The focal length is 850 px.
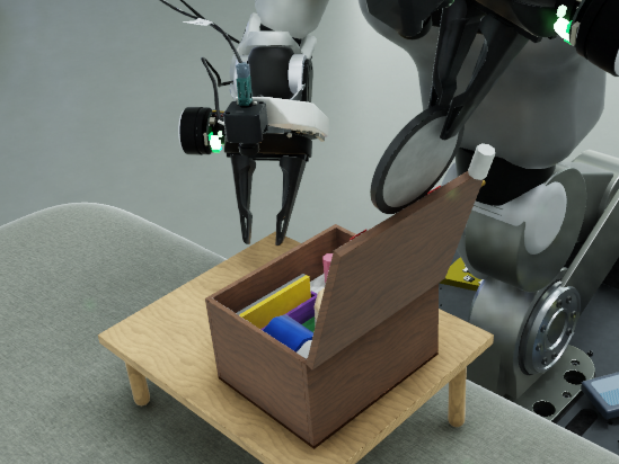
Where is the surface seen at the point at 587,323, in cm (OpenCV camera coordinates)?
(38.3, 12.6, 116.5)

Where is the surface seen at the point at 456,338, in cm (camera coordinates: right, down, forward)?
(11.5, 8.4, 66.7)

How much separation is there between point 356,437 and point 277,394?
0.204 feet

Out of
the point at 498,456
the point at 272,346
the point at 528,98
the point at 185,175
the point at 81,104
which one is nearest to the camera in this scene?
the point at 272,346

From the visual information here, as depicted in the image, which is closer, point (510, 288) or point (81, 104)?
point (510, 288)

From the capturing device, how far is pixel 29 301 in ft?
2.96

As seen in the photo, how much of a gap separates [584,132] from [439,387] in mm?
338

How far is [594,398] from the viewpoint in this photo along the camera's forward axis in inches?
39.71

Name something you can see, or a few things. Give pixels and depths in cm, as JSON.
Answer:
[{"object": "case", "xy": [359, 317], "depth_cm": 53.4}, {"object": "mirror", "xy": [408, 164], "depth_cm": 47.0}, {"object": "lap desk", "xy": [173, 327], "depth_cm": 70.6}]

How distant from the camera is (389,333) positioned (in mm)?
592

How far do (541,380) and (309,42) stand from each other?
510 mm

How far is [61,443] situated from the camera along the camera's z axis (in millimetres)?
714

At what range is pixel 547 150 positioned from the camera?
80.6 centimetres

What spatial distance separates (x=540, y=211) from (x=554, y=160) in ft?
0.21

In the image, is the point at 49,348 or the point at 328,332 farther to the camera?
the point at 49,348

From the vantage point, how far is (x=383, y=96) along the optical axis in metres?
2.21

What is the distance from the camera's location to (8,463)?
2.306 ft

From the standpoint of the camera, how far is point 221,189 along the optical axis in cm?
184.5
